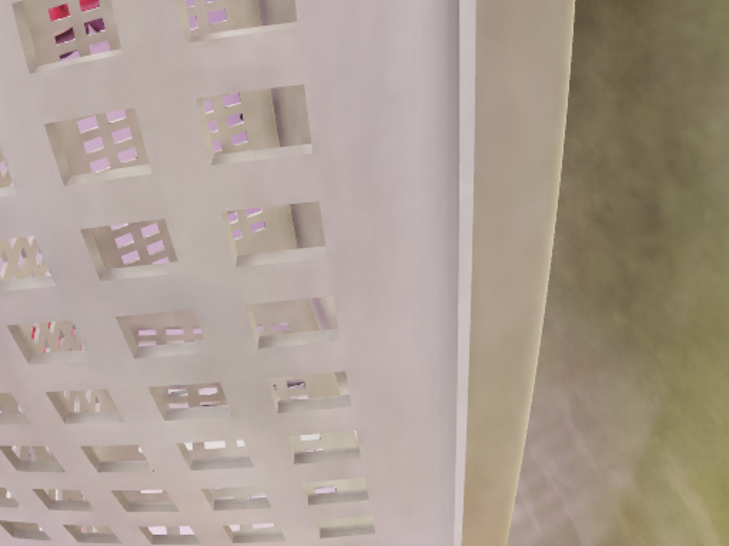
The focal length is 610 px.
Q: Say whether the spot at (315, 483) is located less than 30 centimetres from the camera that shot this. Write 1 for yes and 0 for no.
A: 1
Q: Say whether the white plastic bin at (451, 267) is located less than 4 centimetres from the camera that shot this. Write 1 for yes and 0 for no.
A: 0
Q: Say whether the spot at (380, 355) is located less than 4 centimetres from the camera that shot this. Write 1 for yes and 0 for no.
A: 0
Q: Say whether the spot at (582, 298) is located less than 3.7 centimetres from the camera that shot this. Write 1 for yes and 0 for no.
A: 0
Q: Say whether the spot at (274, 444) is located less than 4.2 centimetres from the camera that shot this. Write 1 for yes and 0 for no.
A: 0
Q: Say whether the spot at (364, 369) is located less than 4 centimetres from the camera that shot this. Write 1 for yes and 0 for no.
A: 0
